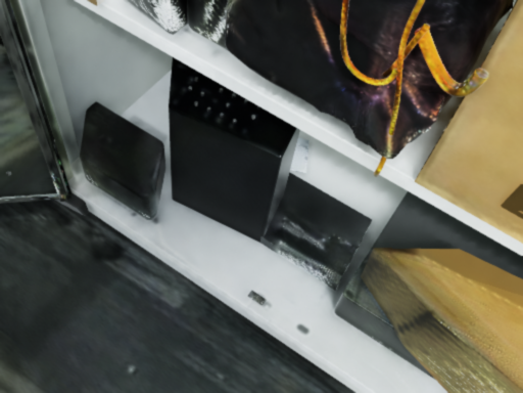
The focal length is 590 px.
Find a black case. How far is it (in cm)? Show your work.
Location: (111, 161)
Edges: (81, 136), (162, 185)
Span in pixels = sqrt((162 - 81)^2 + (185 - 136)^2) = 95 px
Actual span ≈ 15.3 cm
Distance = focal length * actual span / span in pixels = 590 * 15.3 / 95 = 95.0 cm
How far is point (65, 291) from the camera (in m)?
1.108
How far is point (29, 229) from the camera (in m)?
1.170
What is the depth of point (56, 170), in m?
0.930
